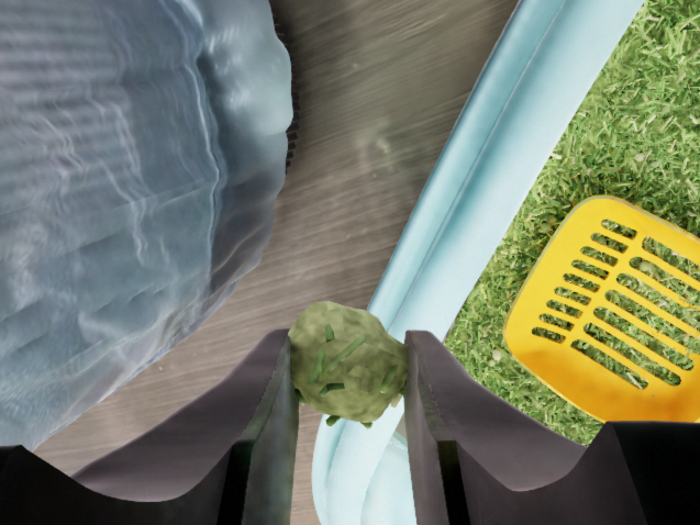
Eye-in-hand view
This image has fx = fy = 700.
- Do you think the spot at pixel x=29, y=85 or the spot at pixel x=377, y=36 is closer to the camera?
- The spot at pixel x=29, y=85
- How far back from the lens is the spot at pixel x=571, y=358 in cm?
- About 37.4 cm
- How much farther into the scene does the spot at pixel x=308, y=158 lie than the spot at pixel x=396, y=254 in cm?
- About 11.5 cm
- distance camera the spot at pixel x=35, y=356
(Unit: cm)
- About 20.9 cm
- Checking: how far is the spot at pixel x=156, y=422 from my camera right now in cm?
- About 55.5 cm
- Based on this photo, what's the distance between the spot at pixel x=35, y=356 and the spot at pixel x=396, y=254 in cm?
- About 16.3 cm
